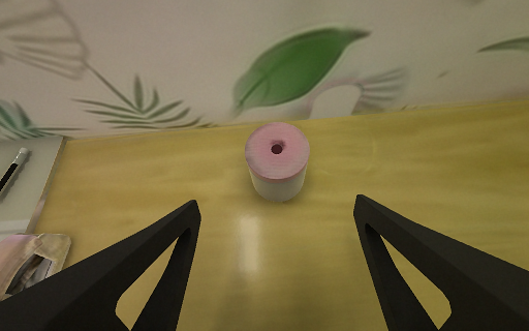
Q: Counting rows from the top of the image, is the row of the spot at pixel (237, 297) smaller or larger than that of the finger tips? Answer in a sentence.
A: The row number is larger for the spot at pixel (237, 297).
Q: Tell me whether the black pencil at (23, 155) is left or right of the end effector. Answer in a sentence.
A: Horizontally, the black pencil at (23, 155) is offset from the gripper to the left.
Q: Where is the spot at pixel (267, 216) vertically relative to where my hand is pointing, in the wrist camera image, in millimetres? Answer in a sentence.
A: Aligning the fingers with the spot at pixel (267, 216), as seen in the wrist camera, takes a vertical move of 58mm down.
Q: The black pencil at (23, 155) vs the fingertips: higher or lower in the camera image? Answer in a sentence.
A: In the camera image, the black pencil at (23, 155) appears higher than the fingertips.
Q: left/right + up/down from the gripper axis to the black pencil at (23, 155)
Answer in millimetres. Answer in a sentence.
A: The alignment correction needed for the black pencil at (23, 155) in the tool frame is 258mm left and 28mm down.
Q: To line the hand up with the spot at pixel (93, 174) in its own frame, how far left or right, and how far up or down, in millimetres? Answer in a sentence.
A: In the gripper's frame, pointing the fingers straight at the spot at pixel (93, 174) calls for a shift of 184mm left and 44mm down.
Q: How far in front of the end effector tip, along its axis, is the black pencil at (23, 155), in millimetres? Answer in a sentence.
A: The black pencil at (23, 155) lies ahead of the gripper tips, along the gripper axis, by 99mm.
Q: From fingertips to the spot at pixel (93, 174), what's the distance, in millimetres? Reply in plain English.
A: Straight-line range from the fingertips to the spot at pixel (93, 174): 209mm.
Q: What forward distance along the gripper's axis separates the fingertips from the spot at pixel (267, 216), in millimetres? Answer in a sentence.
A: Moving straight along its axis, the tool tip reaches the level of the spot at pixel (267, 216) after 50mm.
